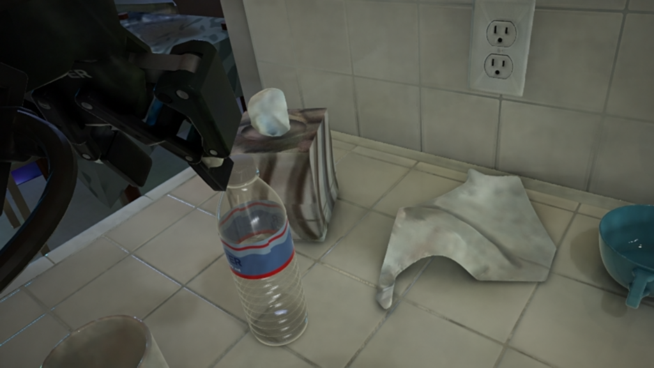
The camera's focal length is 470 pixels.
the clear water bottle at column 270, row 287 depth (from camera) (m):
0.416
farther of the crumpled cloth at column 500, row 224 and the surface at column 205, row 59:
crumpled cloth at column 500, row 224
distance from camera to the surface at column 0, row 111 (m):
0.104
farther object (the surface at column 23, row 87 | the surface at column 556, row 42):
surface at column 556, row 42
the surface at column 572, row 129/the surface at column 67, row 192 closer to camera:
surface at column 67, row 192
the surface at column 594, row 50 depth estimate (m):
0.494
